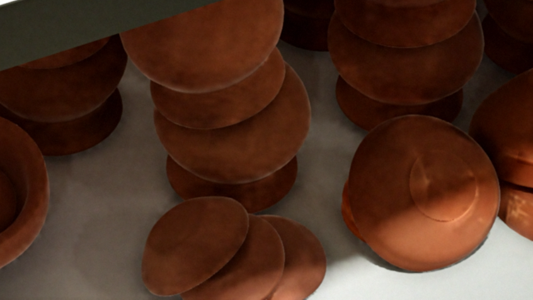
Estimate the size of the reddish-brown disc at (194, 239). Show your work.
True span ≈ 6.6 cm
Opposite edges: (143, 280), (240, 203)
Apparent span = √((240 − 143)² + (280 − 203)²) = 124 px
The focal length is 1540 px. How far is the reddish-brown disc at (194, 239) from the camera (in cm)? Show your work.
Depth = focal length × true span / apparent span = 1540 × 6.6 / 124 = 82.0 cm
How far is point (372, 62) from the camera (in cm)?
86.8
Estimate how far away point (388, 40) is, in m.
0.851
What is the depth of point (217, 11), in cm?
76.4
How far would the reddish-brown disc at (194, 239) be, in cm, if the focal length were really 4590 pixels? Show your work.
Depth = focal length × true span / apparent span = 4590 × 6.6 / 124 = 244.3 cm
